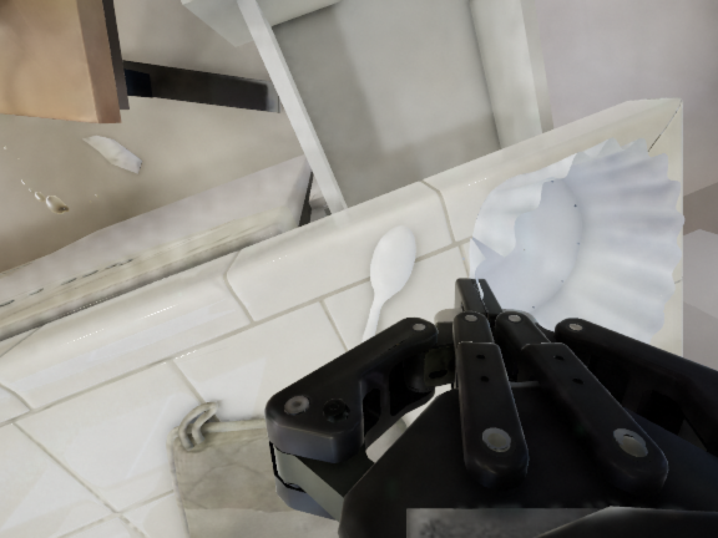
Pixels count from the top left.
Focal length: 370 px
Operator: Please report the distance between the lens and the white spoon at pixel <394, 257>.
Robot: 25.1 cm
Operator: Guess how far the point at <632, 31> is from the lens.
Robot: 102.9 cm
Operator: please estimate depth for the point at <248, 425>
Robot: 29.6 cm
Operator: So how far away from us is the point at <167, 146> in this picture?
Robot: 107.5 cm
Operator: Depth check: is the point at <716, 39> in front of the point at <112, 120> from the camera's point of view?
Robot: No
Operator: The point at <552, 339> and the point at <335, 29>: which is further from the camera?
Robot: The point at <335, 29>
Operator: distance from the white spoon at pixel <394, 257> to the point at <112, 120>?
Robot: 22.7 cm
